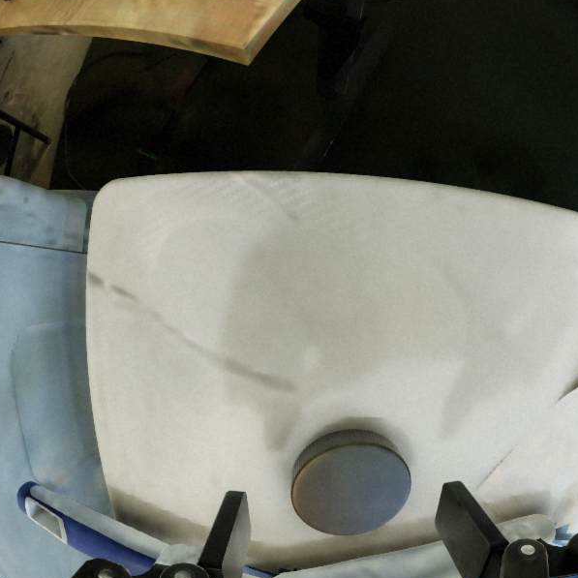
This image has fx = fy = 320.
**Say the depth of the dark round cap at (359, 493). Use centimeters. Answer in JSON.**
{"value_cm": 11.2}

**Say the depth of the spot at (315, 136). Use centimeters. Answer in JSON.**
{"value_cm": 97.0}

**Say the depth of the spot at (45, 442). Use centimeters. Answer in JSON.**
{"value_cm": 18.4}

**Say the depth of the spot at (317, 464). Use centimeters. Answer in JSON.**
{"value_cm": 11.2}

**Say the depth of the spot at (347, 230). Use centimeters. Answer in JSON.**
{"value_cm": 12.2}

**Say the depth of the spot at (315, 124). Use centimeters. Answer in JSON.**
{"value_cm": 106.2}

